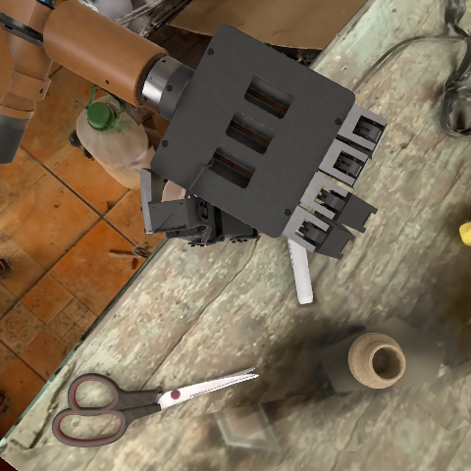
Tell me the width of the small beige hollow cylinder in the real world.
About 5.8 cm.
Work out how far the small beige hollow cylinder is from the camera's viewpoint.
About 44.8 cm.
